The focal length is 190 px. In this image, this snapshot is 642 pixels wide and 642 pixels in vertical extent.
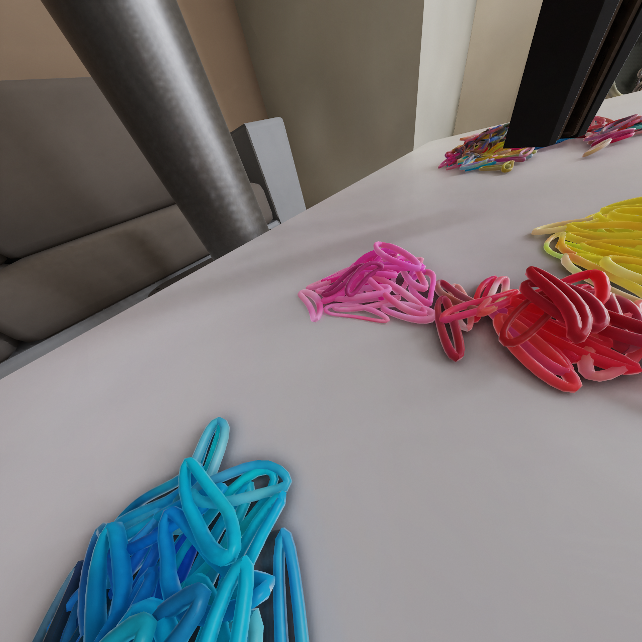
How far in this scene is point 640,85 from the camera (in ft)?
1.733

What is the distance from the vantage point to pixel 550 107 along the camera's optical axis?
8.8cm

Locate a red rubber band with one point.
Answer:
(573, 304)

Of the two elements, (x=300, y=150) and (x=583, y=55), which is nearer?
(x=583, y=55)

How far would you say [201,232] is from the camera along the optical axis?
1.266 feet

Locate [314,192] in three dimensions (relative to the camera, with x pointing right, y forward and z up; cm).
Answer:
(-5.5, 164.2, 113.0)

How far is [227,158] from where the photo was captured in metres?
0.335

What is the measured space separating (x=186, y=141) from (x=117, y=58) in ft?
0.290

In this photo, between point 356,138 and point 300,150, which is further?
point 300,150

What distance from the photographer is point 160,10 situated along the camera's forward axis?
0.236 metres

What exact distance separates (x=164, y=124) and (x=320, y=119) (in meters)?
1.457

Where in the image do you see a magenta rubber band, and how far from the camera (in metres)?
[346, 290], 0.077 metres

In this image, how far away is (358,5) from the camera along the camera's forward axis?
0.856 m

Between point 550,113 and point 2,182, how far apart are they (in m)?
1.390

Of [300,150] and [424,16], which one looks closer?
[424,16]

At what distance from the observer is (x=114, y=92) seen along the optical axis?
0.258 m

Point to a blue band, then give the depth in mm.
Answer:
(182,602), 26 mm

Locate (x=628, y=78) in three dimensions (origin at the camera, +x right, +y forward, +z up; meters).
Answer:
(1.404, 0.851, 1.108)

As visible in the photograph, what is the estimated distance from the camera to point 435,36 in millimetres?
866

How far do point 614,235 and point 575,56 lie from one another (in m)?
0.079
